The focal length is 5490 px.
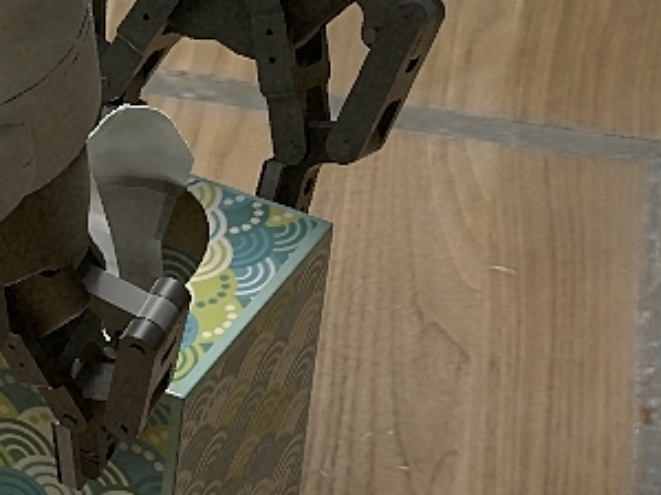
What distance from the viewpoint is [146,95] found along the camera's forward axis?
226.5 centimetres

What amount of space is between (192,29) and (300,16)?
0.129ft

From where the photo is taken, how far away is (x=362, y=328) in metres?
2.147

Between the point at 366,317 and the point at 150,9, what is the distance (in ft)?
1.210

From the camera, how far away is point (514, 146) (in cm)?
226.3

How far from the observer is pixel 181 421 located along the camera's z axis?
171.9cm

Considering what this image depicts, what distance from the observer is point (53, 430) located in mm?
1703

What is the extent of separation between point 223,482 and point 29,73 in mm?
271

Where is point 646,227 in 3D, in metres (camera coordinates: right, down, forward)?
(0.128, -0.008, 2.224)

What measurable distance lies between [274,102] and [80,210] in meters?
0.187

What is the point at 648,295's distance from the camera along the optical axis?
218.5 centimetres

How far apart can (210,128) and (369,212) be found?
82 mm

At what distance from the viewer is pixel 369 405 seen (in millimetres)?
2106

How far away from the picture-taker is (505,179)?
2243 mm

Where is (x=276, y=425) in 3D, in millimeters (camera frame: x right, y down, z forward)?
(-18, 59, 1813)

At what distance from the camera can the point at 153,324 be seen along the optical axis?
1640mm

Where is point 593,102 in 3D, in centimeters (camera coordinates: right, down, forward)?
(11.0, -6.1, 229.7)

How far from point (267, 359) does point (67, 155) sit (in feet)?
0.695
